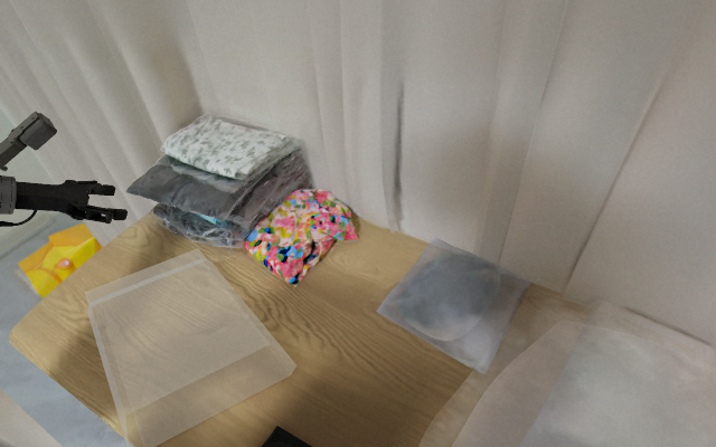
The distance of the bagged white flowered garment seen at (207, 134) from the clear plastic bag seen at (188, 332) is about 43.2 centimeters.
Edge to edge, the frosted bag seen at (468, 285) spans 20.5 centimeters.
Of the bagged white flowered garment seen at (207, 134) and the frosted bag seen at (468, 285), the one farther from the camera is the bagged white flowered garment.
